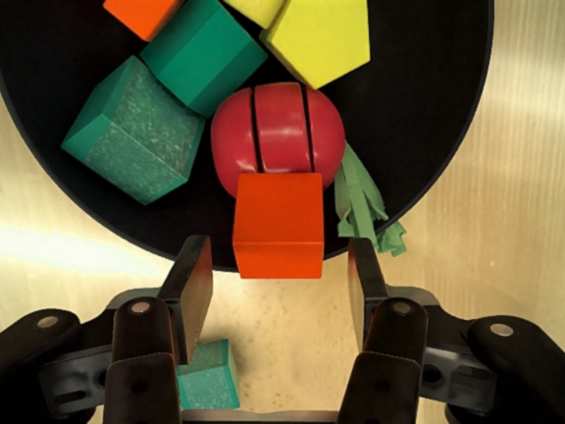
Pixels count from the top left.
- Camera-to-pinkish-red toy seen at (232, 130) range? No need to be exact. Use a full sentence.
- Relative to the camera, the pinkish-red toy seen at (232, 130) sits at a depth of 18 cm.
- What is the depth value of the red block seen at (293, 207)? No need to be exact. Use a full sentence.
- The z-distance from the camera to the red block seen at (293, 207) is 17 cm.
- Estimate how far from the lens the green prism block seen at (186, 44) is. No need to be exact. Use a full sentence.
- The green prism block seen at (186, 44) has a depth from the camera of 18 cm.
